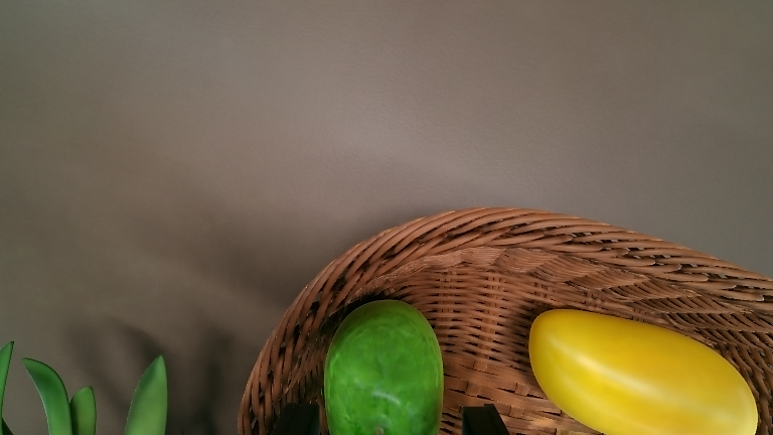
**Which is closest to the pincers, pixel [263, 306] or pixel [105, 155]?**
Should be pixel [263, 306].

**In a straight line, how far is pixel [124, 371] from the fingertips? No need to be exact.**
roughly 8 inches

